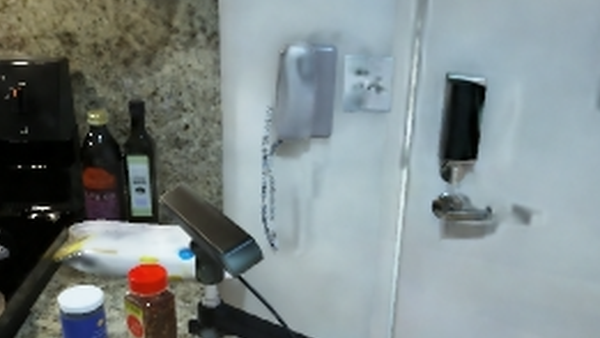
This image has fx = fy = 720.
Relative to the camera, the blue jar @ <83, 325> sits at a depth of 1.10 metres.
Relative to the camera, the surface at <504, 81> sits at a depth of 1.41 metres.
Relative to the camera, the dark bottle @ <145, 169> sits at a depth of 1.42 metres.
Relative to the camera, the surface at <352, 139> sits at a depth of 1.48 metres.
Relative to the camera, the surface at <548, 242> sits at a depth of 1.54 metres.
